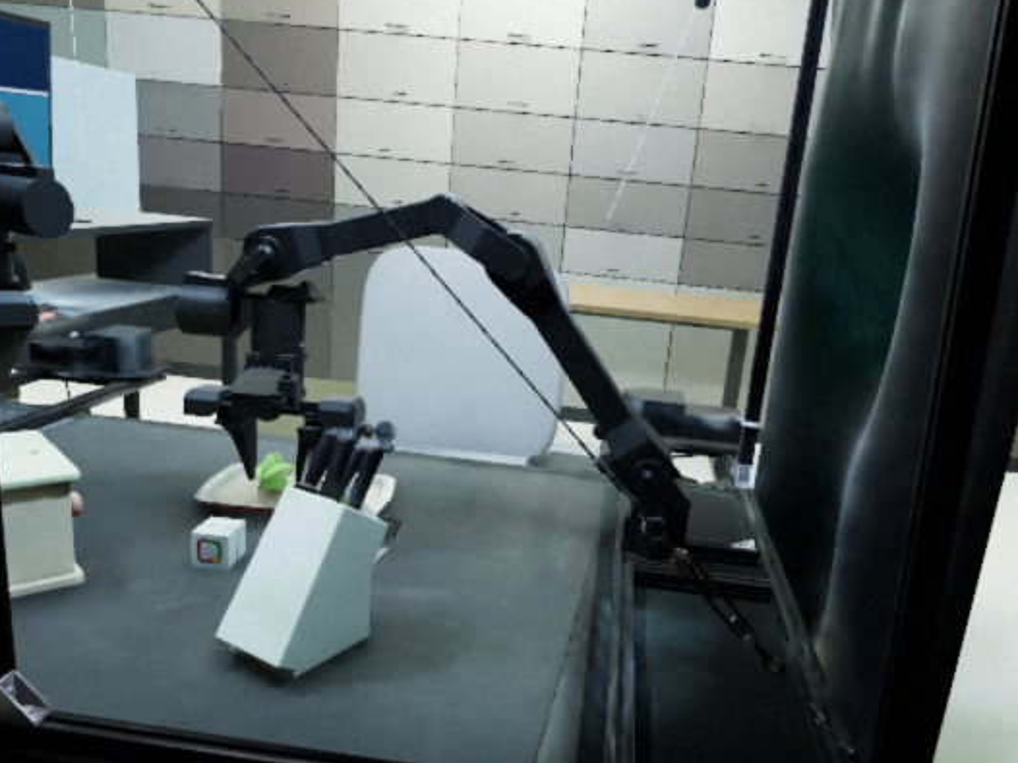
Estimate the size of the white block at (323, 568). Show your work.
True span ≈ 14.0 cm
Edges: (274, 671), (352, 509)
Span in the image = √((352 - 274)² + (671 - 509)²) = 180 px
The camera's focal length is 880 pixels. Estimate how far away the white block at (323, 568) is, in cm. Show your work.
Depth = focal length × true span / span in the image = 880 × 14.0 / 180 = 68.4 cm
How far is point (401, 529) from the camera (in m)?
1.03
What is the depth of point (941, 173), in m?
0.59
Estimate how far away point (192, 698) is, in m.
0.68
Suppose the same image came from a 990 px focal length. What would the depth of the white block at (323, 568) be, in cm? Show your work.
Depth = focal length × true span / span in the image = 990 × 14.0 / 180 = 77.0 cm
